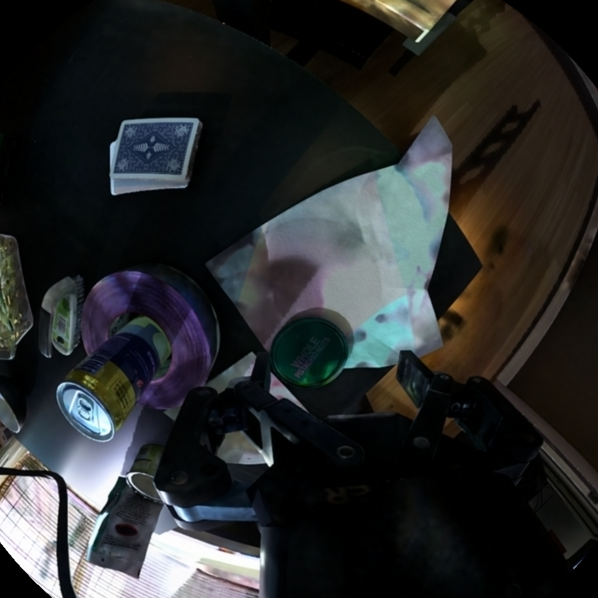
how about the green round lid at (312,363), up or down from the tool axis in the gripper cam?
Move the hand down.
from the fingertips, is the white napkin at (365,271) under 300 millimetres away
yes
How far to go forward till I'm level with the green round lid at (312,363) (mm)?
103 millimetres along the approach axis.
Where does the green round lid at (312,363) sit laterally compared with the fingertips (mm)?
5 millimetres to the left, roughly.
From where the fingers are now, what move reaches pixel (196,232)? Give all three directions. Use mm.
I'd say 122 millimetres to the left, 88 millimetres up and 96 millimetres forward.
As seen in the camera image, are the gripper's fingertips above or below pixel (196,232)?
In the camera image, the gripper's fingertips are below pixel (196,232).
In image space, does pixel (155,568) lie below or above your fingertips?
Pixel (155,568) appears below the fingertips in the picture.
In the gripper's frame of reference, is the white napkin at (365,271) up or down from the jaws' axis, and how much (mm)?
The up/down move of the end effector in its own frame that lines it up with the white napkin at (365,271) is 45 millimetres up.
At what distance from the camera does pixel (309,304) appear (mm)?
Approximately 269 millimetres.
